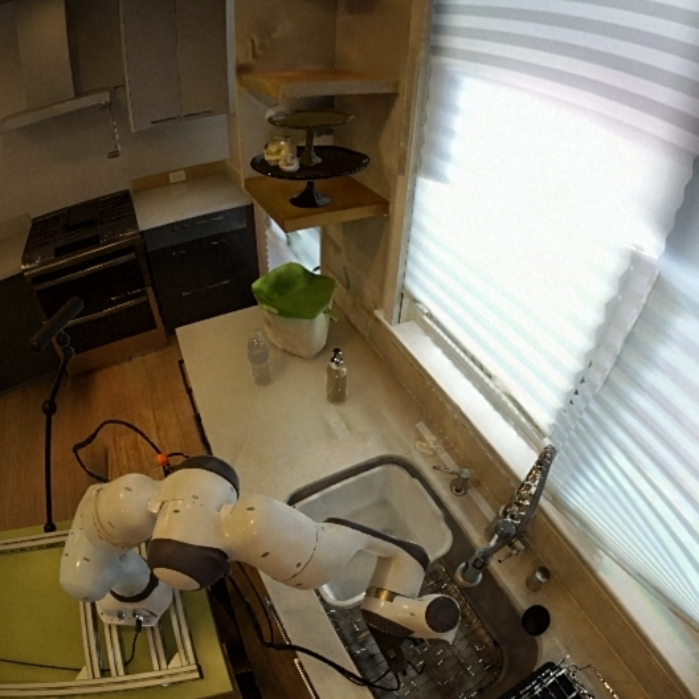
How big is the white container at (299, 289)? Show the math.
Physical span ~ 27.2 cm
Edge pixels: (251, 290), (328, 323)
Span in the image = sqrt((328 - 251)**2 + (323 - 290)**2) = 84 px
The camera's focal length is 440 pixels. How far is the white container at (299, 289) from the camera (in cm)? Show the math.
Depth = focal length * physical span / span in the image = 440 * 27.2 / 84 = 142.5 cm
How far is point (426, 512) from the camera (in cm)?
111.5
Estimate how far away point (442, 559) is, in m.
1.157
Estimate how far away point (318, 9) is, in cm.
101.4
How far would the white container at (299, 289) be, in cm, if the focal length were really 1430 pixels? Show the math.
Depth = focal length * physical span / span in the image = 1430 * 27.2 / 84 = 463.0 cm
